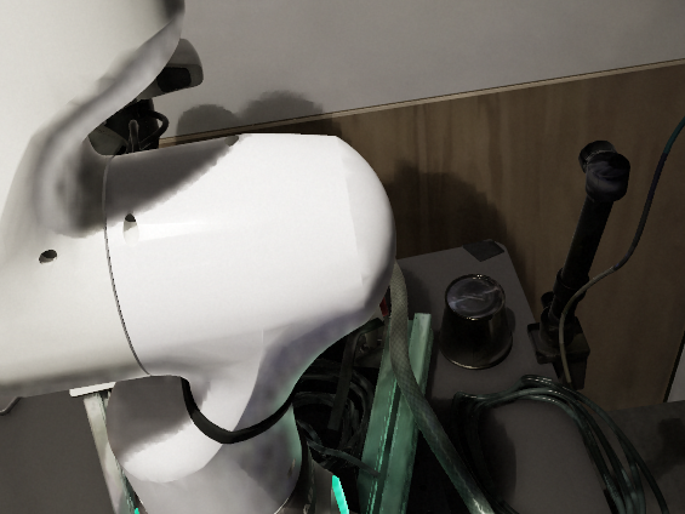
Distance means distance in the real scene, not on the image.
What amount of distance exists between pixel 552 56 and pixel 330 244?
0.904 meters

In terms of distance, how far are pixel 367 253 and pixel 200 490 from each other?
0.187 metres

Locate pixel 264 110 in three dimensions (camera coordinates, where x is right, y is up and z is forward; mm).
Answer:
(-107, 201, 1214)

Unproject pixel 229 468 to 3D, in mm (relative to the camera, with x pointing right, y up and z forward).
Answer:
(-62, -117, 484)

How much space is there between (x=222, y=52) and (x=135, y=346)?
80.8 cm

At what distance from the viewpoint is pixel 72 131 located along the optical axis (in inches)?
13.16

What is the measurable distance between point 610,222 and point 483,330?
2.369 ft

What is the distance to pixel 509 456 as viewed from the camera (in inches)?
30.78

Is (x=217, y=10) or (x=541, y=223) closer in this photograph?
(x=217, y=10)

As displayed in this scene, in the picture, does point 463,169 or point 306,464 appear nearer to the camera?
point 306,464

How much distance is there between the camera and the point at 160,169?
1.304 feet

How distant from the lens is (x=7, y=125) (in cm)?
32.5

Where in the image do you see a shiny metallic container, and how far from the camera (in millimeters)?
[479, 325], 813 millimeters

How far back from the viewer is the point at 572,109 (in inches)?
50.21

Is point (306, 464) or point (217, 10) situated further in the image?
point (217, 10)

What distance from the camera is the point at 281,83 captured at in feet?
3.883

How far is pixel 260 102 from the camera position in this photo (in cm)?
120.3

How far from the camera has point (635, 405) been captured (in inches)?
74.25
